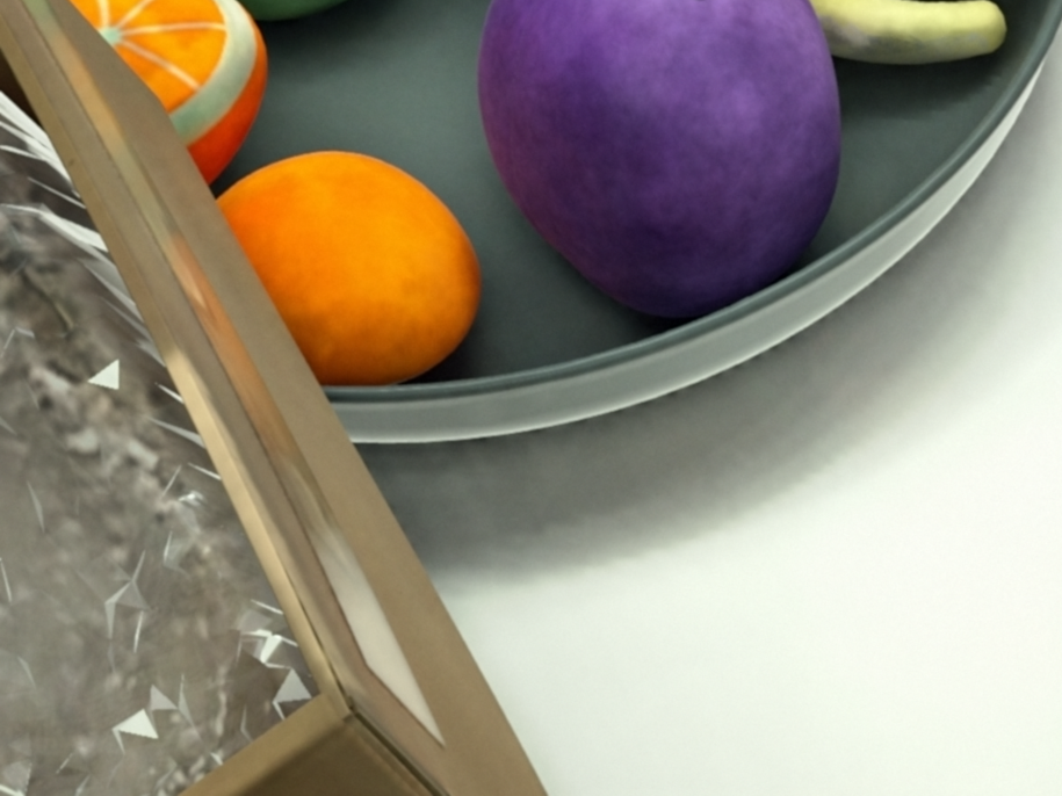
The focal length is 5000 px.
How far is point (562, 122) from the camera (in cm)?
91.3
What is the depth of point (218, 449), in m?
0.738
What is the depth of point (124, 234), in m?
0.774
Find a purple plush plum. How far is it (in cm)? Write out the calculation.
Pixel: (665, 142)
Opposite edges: (496, 170), (827, 46)
Size in the image = √((827 - 496)² + (170 - 46)²) = 353 px
True size ≈ 6.8 cm
Depth = focal length × true size / size in the image = 5000 × 6.8 / 353 = 96.3 cm
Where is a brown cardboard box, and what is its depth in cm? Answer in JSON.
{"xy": [291, 461], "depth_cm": 78.0}
